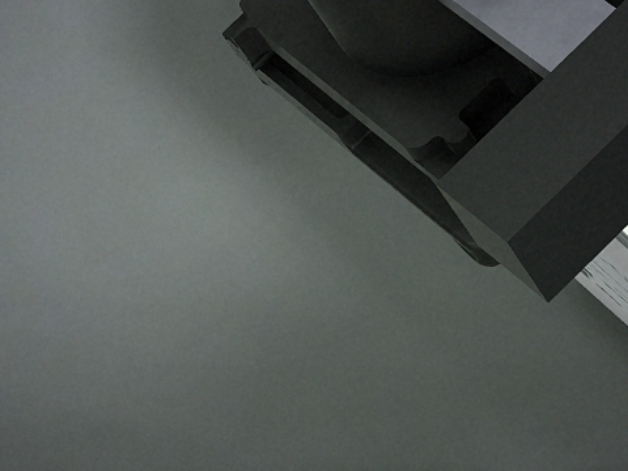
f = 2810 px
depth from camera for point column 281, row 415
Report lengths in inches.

32.3 inches

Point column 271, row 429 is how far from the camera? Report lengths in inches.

32.3 inches

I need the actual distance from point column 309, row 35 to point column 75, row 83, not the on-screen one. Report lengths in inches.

7.9 inches

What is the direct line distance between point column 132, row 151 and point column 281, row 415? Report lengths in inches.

3.9 inches

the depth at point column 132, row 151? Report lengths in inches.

33.9 inches

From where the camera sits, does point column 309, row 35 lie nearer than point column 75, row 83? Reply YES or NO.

YES

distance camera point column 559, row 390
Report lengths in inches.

32.2 inches

